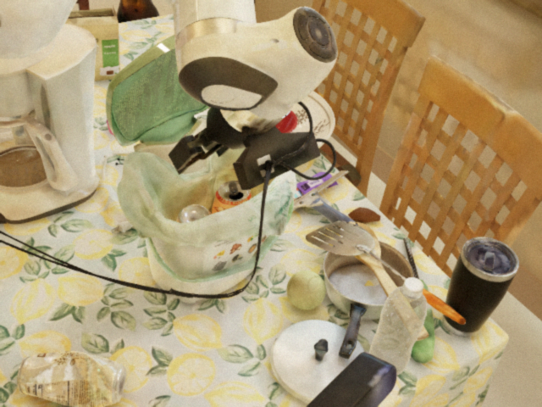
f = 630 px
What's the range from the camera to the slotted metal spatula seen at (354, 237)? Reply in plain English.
It's roughly 115.7cm from the lens.
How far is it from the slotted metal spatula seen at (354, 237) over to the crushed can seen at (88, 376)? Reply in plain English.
Just about 51.7cm.
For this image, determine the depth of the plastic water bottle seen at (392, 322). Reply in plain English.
Its depth is about 92.8cm.
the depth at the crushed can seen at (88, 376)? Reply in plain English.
90.9cm from the camera.
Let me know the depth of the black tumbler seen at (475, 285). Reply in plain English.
Around 99.0cm.
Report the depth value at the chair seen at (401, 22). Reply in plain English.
Estimated at 165.2cm.
